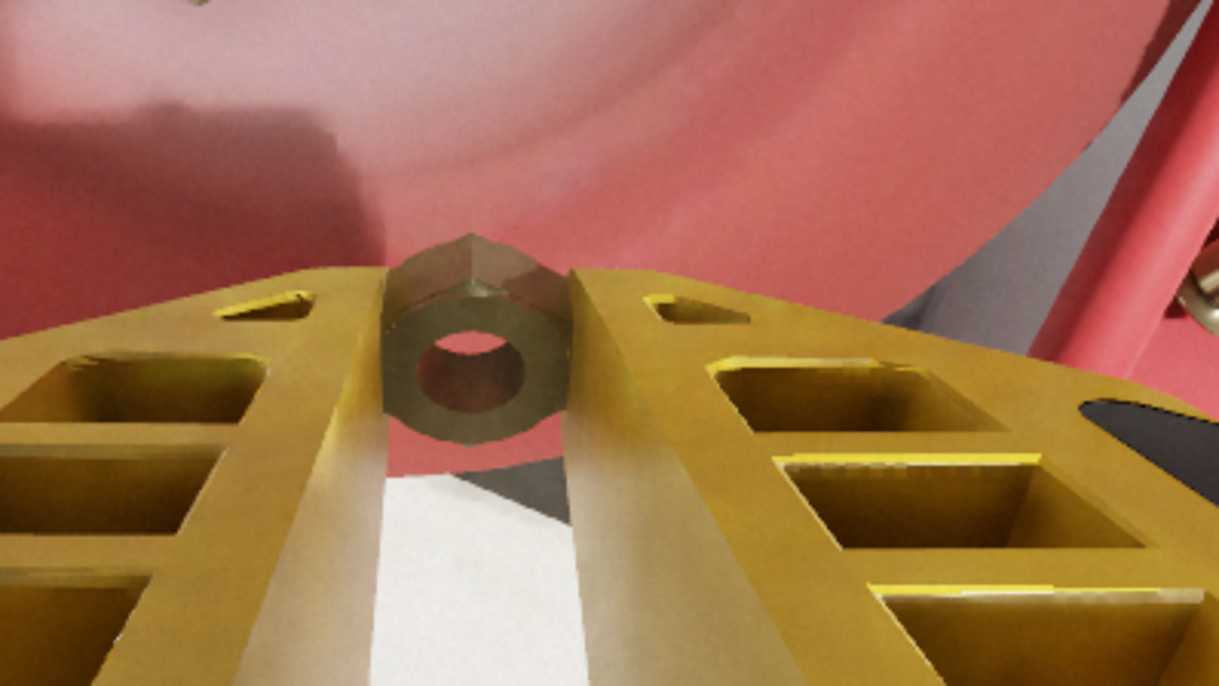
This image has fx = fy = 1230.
[INFO] camera depth of the dark metal nut near [464, 298]: 7.9 centimetres
[INFO] width of the dark metal nut near [464, 298] in scene: 1.3 centimetres
